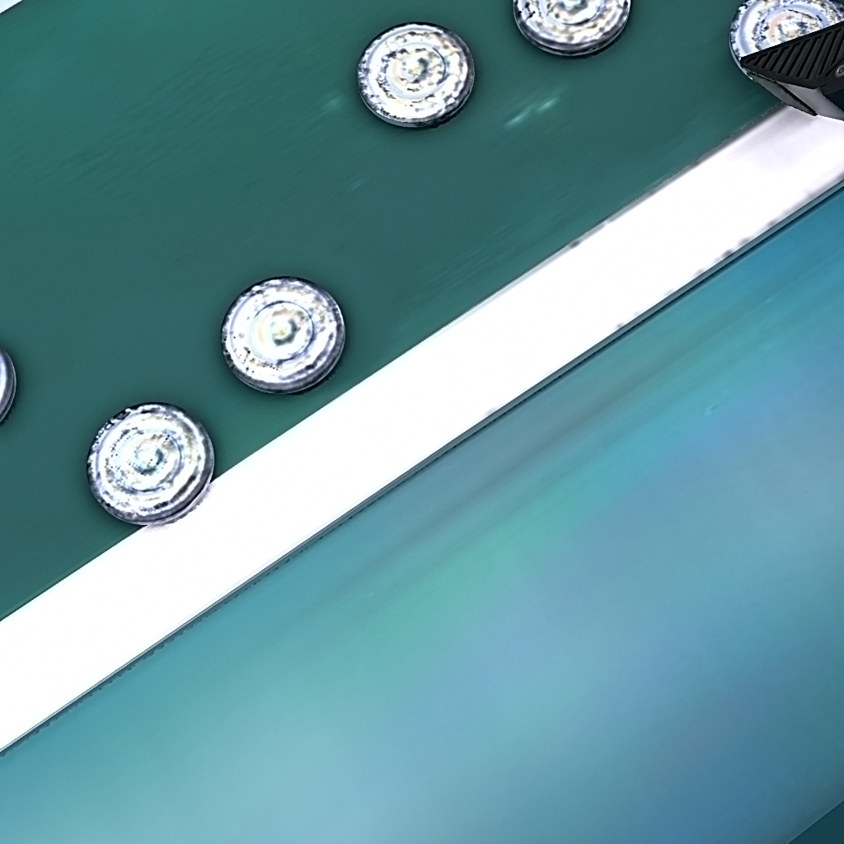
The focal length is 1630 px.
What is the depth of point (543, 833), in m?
0.556
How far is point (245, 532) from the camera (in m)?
0.598
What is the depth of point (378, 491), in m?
0.600
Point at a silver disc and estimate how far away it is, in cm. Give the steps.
Location: (166, 480)
Edge pixels: (104, 509), (196, 417)
Apparent size = sqrt((196 - 104)^2 + (509 - 417)^2) = 130 px
Actual size: about 4.7 cm
Distance from the camera = focal length * actual size / apparent size = 1630 * 4.7 / 130 = 58.9 cm
